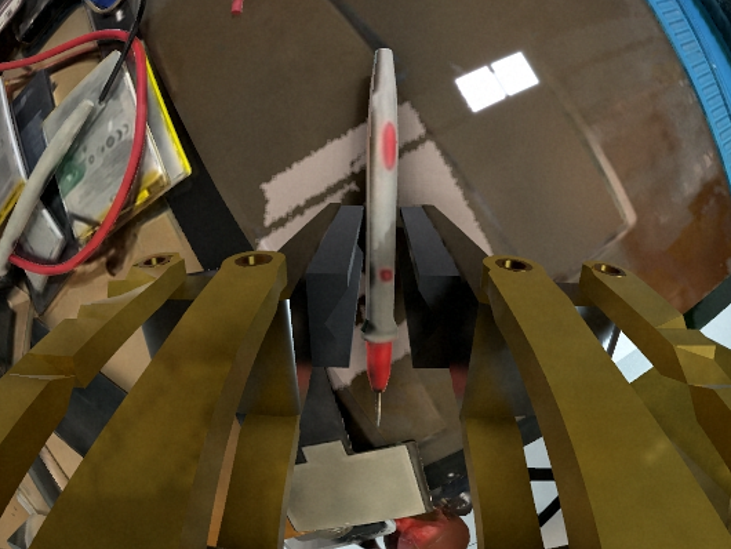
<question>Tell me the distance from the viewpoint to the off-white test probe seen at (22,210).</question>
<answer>12.8 cm.</answer>
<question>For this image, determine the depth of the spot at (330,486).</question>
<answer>16.9 cm.</answer>
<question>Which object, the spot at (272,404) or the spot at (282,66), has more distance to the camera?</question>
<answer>The spot at (282,66).</answer>
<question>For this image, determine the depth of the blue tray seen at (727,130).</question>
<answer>12.6 cm.</answer>
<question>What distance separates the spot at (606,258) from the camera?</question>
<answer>14.6 cm.</answer>
